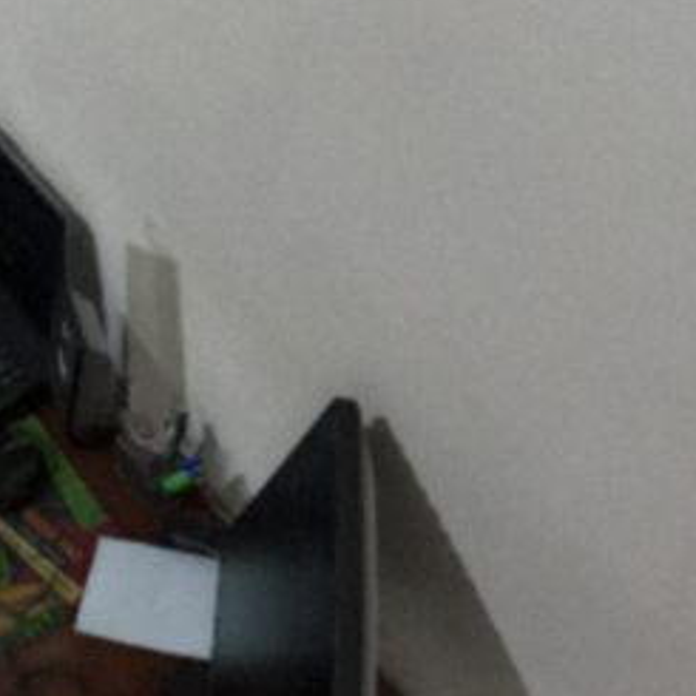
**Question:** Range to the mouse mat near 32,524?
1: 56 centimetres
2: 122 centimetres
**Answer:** 1: 56 centimetres

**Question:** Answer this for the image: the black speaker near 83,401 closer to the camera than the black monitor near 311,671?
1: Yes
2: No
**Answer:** 2: No

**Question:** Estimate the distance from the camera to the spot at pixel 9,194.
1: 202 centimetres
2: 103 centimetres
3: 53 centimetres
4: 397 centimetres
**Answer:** 3: 53 centimetres

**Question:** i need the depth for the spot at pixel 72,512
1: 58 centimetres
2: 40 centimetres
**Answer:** 1: 58 centimetres

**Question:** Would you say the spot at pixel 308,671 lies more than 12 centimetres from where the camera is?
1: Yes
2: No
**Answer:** 1: Yes

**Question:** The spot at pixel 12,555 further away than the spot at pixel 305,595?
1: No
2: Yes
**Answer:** 2: Yes

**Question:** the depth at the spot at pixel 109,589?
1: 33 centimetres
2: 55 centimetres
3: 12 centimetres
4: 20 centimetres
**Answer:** 2: 55 centimetres

